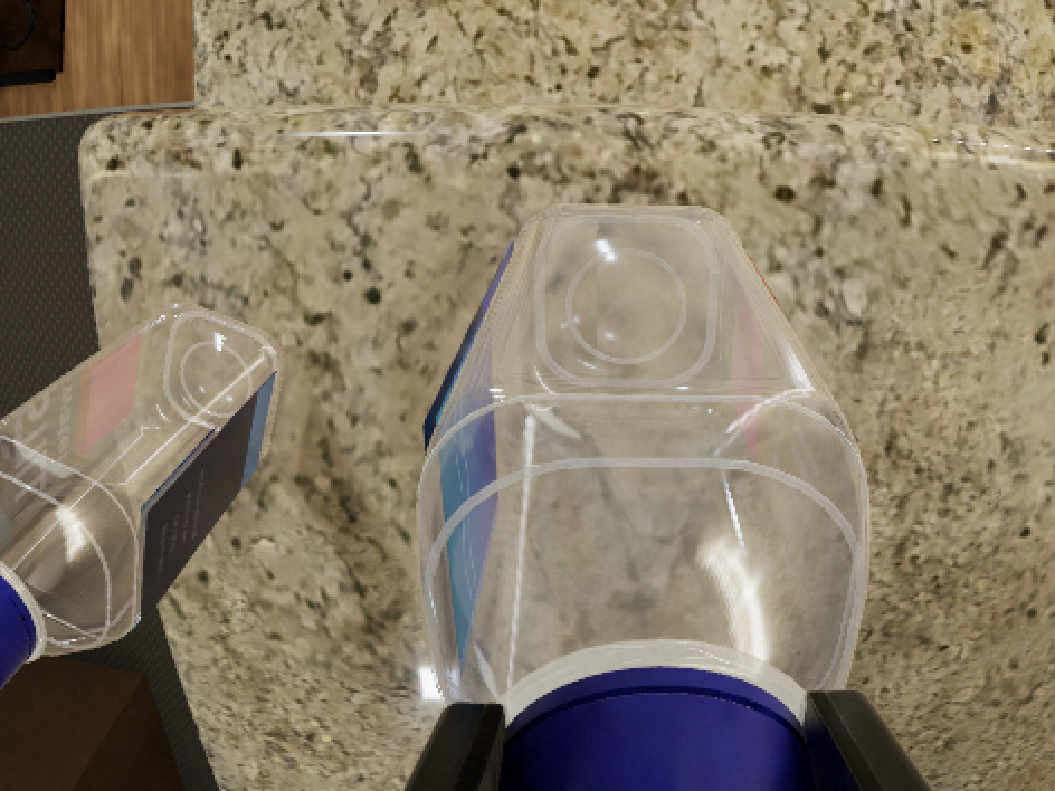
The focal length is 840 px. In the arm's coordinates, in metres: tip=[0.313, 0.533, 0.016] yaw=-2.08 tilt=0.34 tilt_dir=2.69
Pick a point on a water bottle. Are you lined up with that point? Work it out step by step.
Water bottle: at (689, 403)
Going straight down, the gripper lands at: (644, 647)
Gap right in the image ≈ 0.005 m
Gap up in the image ≈ 0.029 m
Image right, in the arm's axes = (cos(yaw), sin(yaw)) = (cos(-2.08), sin(-2.08)) = (-0.487, -0.873)
Image up, in the arm's axes = (-sin(yaw), cos(yaw)) = (0.873, -0.487)
Move = gap right × image right + gap up × image up = 0.005 × (-0.487, -0.873) + 0.029 × (0.873, -0.487) = (0.023, -0.018) m
New position = tip + move = (0.313, 0.533) + (0.023, -0.018) = (0.336, 0.515) m
Length of the move = √(0.023² + (-0.018)²) = 0.029 m
Lined up (within 0.02 m)? 0.029 ≥ 0.02, so no
